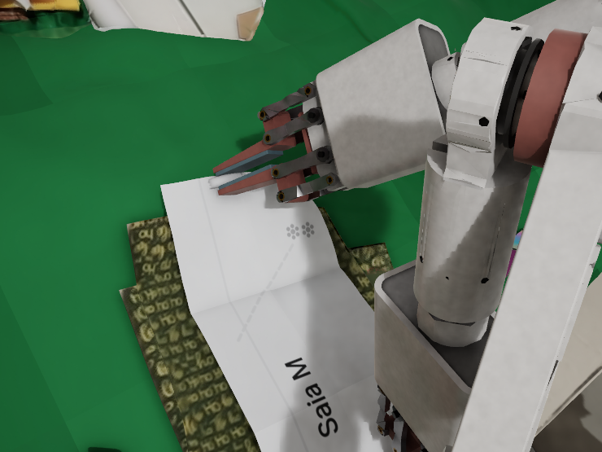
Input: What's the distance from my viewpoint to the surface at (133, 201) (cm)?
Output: Measured from the camera, the surface at (133, 201) is 53.7 centimetres away.
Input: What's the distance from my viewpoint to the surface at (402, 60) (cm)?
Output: Measured from the camera, the surface at (402, 60) is 37.7 centimetres away.
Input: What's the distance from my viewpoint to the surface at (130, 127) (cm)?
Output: Measured from the camera, the surface at (130, 127) is 57.9 centimetres away.
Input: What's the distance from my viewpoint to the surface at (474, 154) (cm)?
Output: Measured from the camera, the surface at (474, 154) is 22.0 centimetres away.
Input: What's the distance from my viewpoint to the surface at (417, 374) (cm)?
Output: Measured from the camera, the surface at (417, 374) is 31.2 centimetres away.
